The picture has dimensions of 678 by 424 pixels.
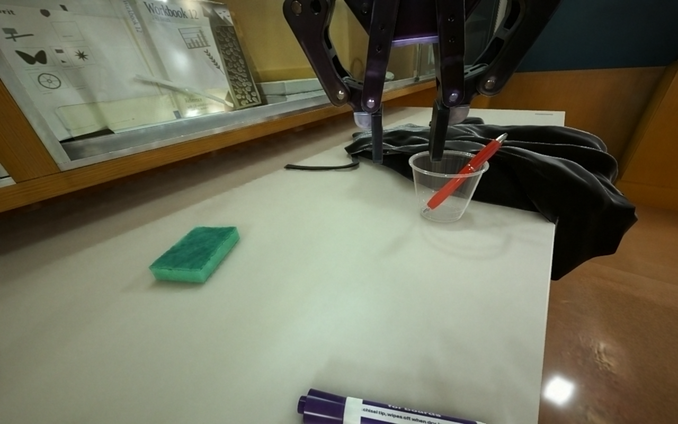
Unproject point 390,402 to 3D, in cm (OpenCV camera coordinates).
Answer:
(3.4, 12.4, 16.5)

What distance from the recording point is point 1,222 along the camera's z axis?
0.43m

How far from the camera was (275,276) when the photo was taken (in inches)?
10.78

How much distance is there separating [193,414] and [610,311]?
5.036 feet

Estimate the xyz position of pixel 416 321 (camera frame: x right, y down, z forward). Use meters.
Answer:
(0.066, 0.093, 0.215)

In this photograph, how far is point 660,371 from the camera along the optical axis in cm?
84.4

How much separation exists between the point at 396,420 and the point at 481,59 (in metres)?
0.22

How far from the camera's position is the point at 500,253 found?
282mm

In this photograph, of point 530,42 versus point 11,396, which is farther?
point 11,396

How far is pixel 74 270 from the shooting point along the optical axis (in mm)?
305

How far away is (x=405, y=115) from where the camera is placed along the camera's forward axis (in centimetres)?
105.6

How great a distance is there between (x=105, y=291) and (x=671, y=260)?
7.100ft

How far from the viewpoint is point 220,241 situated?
305 mm

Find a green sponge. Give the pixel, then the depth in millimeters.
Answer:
[203, 246], 298 millimeters

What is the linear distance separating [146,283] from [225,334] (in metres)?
0.13

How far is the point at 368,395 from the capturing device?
0.17 m

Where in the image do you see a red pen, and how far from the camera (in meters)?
(482,158), 0.313 meters

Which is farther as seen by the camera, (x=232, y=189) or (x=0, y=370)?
(x=232, y=189)

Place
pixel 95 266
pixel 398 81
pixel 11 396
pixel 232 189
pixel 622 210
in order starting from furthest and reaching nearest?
1. pixel 398 81
2. pixel 232 189
3. pixel 622 210
4. pixel 95 266
5. pixel 11 396
